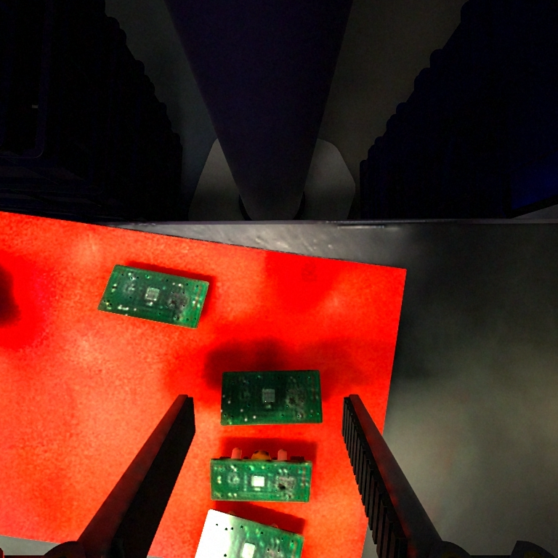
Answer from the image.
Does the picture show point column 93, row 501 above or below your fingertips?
below
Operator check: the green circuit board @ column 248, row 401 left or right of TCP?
left
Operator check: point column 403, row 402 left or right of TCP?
right
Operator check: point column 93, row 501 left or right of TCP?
left
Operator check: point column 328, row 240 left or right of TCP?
right
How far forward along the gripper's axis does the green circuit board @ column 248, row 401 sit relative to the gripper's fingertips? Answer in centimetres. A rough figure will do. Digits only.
1
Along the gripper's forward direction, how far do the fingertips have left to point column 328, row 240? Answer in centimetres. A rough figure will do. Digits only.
5
